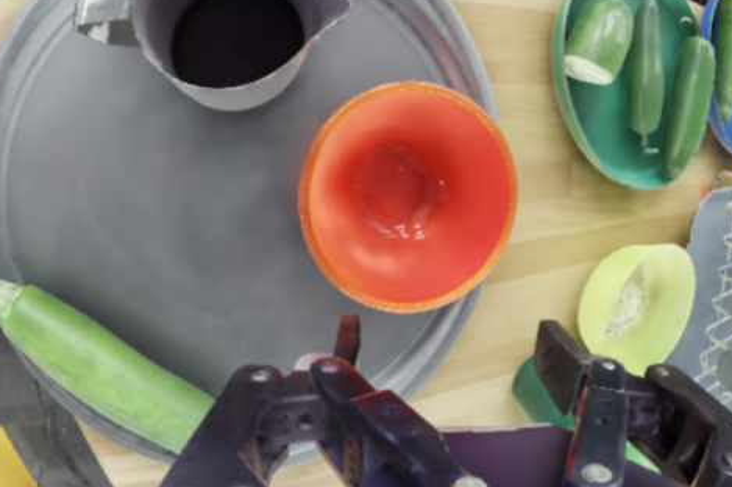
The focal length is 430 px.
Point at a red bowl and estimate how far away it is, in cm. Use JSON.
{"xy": [426, 209], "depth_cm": 24.9}
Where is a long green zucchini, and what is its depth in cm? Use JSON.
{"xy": [50, 320], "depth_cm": 17.1}
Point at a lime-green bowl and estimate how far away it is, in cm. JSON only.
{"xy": [675, 297], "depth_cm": 32.5}
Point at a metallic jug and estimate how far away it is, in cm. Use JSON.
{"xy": [194, 13], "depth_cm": 17.9}
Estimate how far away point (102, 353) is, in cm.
18.5
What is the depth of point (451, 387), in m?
0.308
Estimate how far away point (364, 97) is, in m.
0.174
